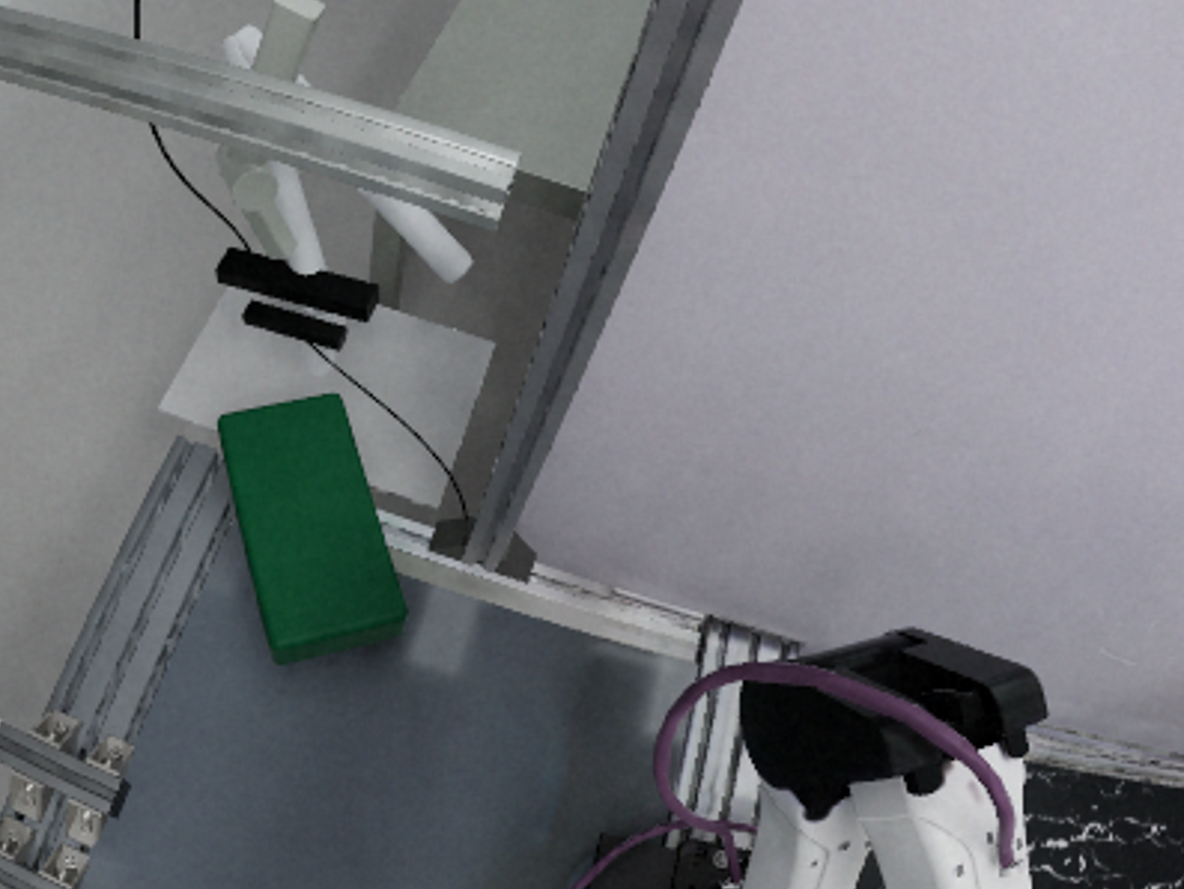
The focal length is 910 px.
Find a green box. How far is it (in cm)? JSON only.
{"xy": [311, 541], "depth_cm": 68.3}
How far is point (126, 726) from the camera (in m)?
0.630
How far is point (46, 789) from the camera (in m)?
0.569
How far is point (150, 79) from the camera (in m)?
0.419
